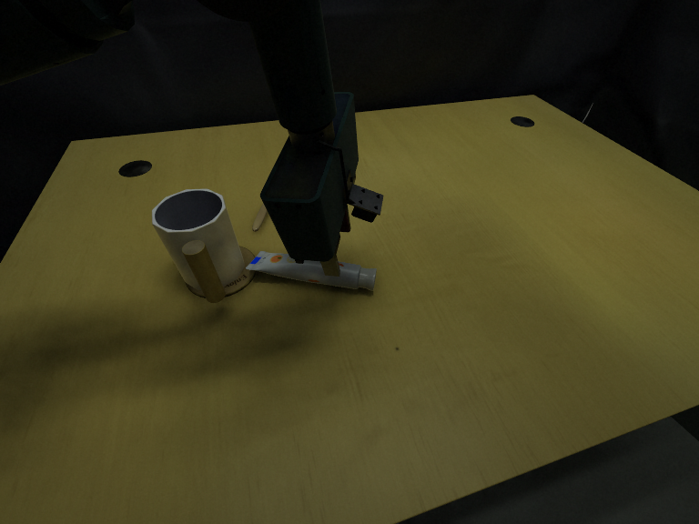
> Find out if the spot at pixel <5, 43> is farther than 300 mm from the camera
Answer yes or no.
No
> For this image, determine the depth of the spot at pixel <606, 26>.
Roughly 874 mm
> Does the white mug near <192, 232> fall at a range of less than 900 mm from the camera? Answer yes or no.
Yes
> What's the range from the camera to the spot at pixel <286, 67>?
Roughly 204 mm
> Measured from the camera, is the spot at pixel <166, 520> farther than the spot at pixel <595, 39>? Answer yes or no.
No
